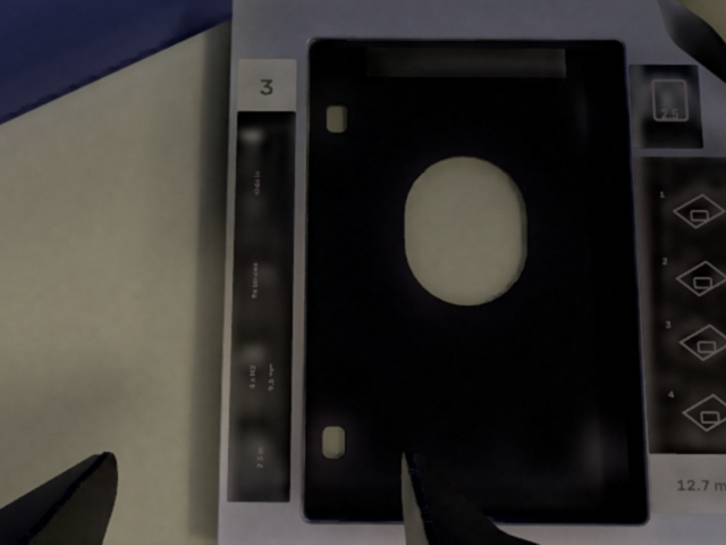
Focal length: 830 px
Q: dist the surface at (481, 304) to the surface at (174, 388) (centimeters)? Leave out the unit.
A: 7.3
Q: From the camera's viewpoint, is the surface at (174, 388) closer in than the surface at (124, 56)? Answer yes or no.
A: yes
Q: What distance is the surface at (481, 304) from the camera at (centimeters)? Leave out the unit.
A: 19.4
